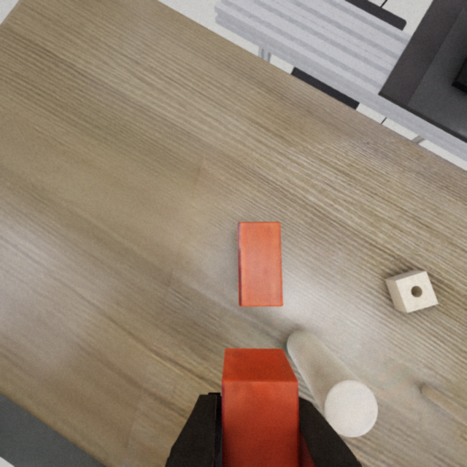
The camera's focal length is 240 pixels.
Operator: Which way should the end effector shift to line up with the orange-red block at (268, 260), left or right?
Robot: Right.
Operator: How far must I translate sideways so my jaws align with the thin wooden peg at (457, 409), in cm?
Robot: Right 16.0cm.
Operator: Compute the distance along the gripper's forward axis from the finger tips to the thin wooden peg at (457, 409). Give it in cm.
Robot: Approx. 7.3cm.
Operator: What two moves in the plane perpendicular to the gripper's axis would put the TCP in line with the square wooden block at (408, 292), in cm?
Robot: Right 14.1cm, then up 4.2cm.
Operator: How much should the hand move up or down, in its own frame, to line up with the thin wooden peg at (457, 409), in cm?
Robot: Down 4.2cm.
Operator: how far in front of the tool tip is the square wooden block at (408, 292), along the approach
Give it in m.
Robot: Approx. 0.093m.
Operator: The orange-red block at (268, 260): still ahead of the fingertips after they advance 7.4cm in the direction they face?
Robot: No.
